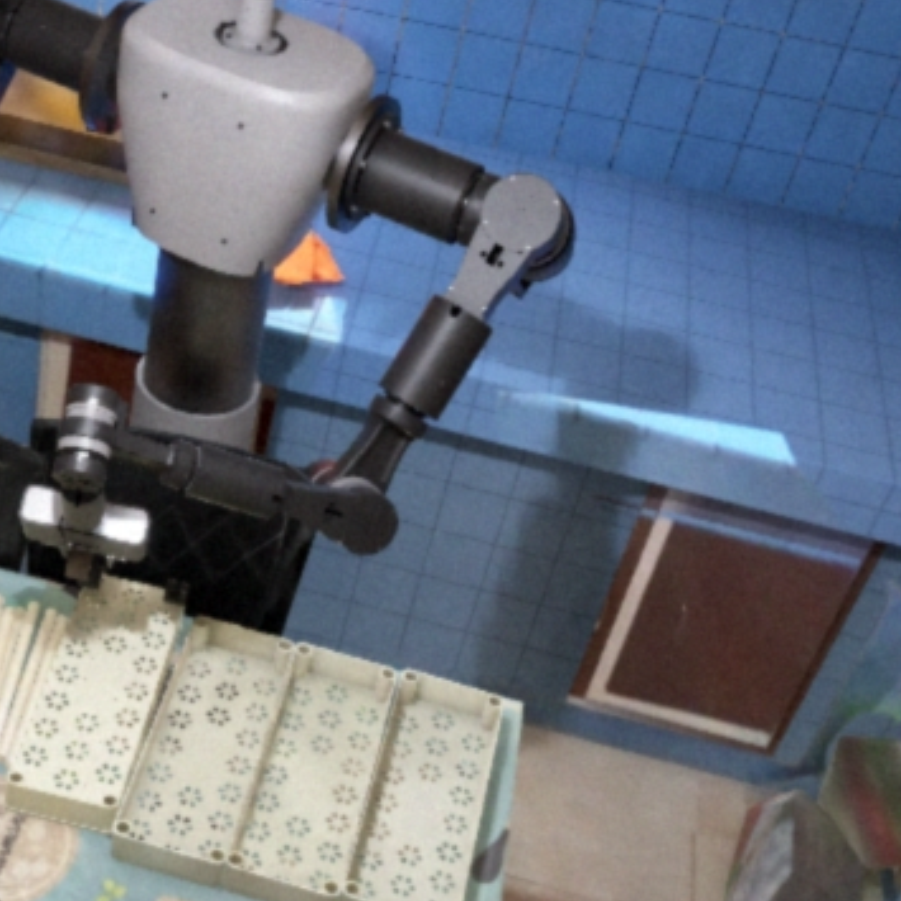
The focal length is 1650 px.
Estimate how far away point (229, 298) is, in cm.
217.9
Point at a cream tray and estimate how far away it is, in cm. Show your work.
Position in the image: (214, 653)
Opposite edges: (149, 733), (255, 766)
Apparent size = sqrt((255 - 149)**2 + (766 - 733)**2) = 111 px
Physical size ~ 13.5 cm
Depth = focal length * physical size / apparent size = 1650 * 13.5 / 111 = 200.7 cm
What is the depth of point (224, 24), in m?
2.017
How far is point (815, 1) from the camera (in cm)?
286.0
